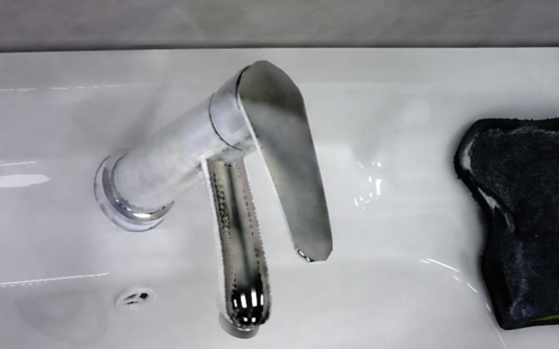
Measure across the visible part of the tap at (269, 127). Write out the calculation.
Physical size: about 9.5 cm
Edges: (235, 74), (329, 220)
Size in pixels = sqrt((329 - 235)^2 + (220 - 74)^2) = 174 px
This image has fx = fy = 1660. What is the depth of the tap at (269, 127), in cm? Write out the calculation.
Distance from the camera = focal length * physical size / size in pixels = 1660 * 9.5 / 174 = 90.6 cm
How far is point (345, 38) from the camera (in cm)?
110.4
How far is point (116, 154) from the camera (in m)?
1.06
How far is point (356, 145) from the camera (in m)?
1.15
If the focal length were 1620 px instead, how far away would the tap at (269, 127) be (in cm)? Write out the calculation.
Distance from the camera = focal length * physical size / size in pixels = 1620 * 9.5 / 174 = 88.4 cm
